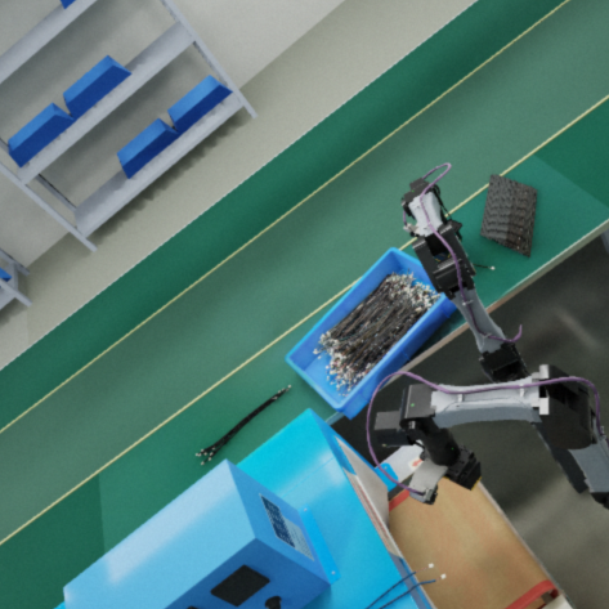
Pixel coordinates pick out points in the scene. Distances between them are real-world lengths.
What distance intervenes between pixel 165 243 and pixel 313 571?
6.162ft

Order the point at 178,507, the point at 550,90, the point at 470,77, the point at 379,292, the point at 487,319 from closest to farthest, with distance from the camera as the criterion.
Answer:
the point at 178,507, the point at 487,319, the point at 379,292, the point at 550,90, the point at 470,77

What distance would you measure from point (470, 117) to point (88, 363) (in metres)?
1.623

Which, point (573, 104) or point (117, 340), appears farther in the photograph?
point (117, 340)

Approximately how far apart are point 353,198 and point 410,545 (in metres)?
1.168

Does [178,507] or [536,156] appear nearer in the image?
[178,507]

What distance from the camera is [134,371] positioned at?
7.694 ft

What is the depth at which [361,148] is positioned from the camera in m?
2.421

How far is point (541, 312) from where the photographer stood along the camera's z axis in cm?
244.4

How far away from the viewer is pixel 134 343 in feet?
8.062

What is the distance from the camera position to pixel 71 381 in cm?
253.5

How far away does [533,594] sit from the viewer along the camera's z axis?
51.57 inches

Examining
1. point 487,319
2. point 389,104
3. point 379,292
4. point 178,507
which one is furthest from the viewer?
point 389,104

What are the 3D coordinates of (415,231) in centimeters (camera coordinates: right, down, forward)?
(29.2, -19.3, 177.2)

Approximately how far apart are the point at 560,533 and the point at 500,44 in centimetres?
162.7

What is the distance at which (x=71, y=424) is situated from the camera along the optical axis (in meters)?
2.360

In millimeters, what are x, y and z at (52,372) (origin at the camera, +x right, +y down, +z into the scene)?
(-984, 267, 2658)

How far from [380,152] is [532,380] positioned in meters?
1.434

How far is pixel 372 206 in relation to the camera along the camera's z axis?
2171 mm

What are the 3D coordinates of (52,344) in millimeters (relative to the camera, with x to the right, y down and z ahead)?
(-1035, 165, 2802)

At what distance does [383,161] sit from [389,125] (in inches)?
7.71

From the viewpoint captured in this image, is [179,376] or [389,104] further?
[389,104]

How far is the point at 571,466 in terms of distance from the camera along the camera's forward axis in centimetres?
186.5
